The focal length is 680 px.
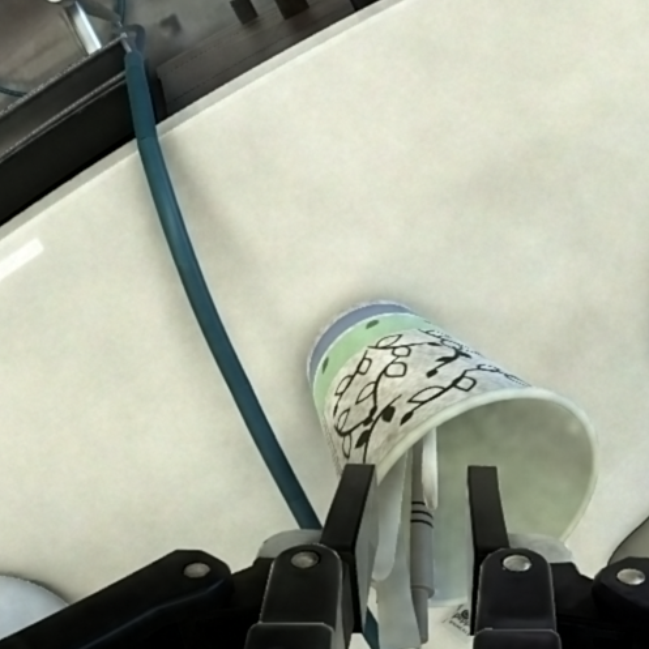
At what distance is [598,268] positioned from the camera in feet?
1.064

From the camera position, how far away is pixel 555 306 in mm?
326

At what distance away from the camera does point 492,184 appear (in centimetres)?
28.9

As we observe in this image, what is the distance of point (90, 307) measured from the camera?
265mm

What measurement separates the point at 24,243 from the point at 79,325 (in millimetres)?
40

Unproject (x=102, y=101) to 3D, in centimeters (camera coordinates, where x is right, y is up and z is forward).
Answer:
(-10.3, 9.6, 28.4)

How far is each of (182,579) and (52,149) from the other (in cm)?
23.6

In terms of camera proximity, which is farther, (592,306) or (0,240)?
(592,306)

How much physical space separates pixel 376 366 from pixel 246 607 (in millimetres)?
135

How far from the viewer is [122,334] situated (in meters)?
0.273

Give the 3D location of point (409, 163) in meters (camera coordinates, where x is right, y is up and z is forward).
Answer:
(0.035, 0.067, 0.275)

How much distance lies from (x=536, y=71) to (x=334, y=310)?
0.455 ft

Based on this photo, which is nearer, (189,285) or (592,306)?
(189,285)

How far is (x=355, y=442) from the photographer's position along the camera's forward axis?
216 mm

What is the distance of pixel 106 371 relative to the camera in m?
0.278

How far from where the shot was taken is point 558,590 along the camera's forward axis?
0.107 metres

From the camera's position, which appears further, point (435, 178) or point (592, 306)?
point (592, 306)
